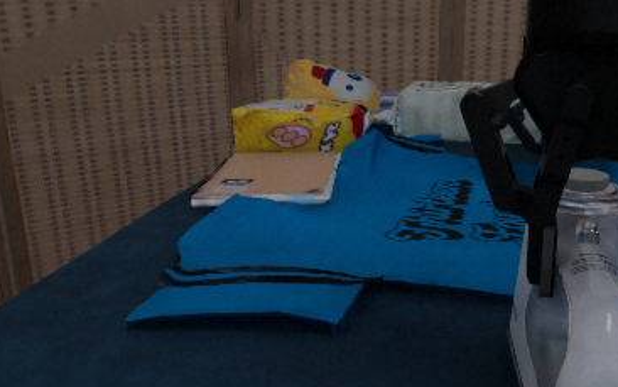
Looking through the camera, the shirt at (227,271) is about 0.55 m away.
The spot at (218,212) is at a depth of 0.67 m.
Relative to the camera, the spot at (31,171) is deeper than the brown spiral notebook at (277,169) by 0.52 m.
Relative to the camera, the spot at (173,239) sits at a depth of 0.66 m.
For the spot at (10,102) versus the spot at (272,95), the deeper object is the spot at (272,95).
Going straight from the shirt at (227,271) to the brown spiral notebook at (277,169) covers 0.32 m.
